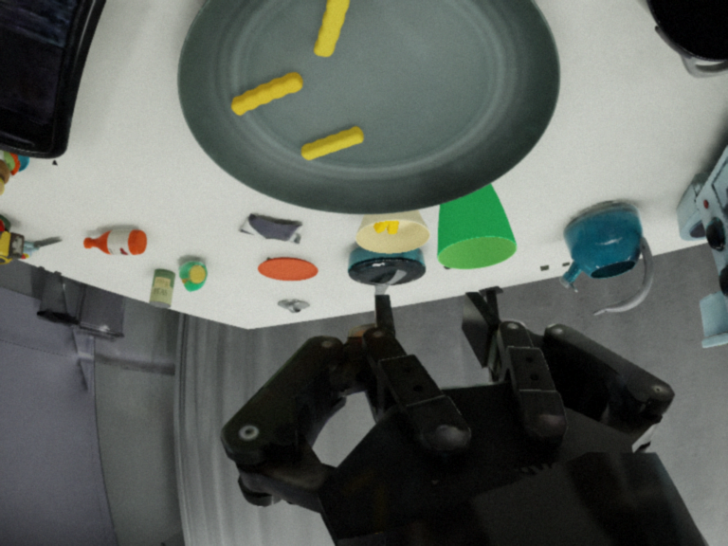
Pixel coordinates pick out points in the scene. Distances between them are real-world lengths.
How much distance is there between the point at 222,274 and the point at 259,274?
0.070m

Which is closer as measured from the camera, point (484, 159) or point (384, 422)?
point (384, 422)

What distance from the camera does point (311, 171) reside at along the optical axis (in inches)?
11.66

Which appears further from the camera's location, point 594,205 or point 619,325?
point 619,325

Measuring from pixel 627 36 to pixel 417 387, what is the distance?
264 millimetres

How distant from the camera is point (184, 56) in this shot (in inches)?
5.77

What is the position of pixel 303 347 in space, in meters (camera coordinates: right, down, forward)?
(-0.021, 0.026, 0.115)

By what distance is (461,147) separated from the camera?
0.882 ft

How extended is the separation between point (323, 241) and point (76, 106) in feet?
1.122

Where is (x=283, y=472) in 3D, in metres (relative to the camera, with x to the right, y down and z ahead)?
(-0.020, 0.049, 0.073)

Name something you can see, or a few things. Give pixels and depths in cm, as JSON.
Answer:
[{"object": "dark crumpled rectangle", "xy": [287, 234], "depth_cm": 42.6}, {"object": "green can", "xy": [163, 286], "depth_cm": 53.2}, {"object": "teal kettle", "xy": [615, 237], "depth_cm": 34.4}, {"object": "red ketchup bottle", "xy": [133, 246], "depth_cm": 38.7}, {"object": "frying pan", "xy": [376, 273], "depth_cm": 47.8}, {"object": "green cup", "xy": [481, 245], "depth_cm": 34.7}]

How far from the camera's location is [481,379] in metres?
1.024

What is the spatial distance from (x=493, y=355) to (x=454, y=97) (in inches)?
7.23

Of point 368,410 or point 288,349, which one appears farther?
point 288,349

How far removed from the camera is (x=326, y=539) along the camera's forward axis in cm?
114.1

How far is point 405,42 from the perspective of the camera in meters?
0.176

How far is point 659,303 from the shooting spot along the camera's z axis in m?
0.750

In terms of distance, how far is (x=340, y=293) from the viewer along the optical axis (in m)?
0.688
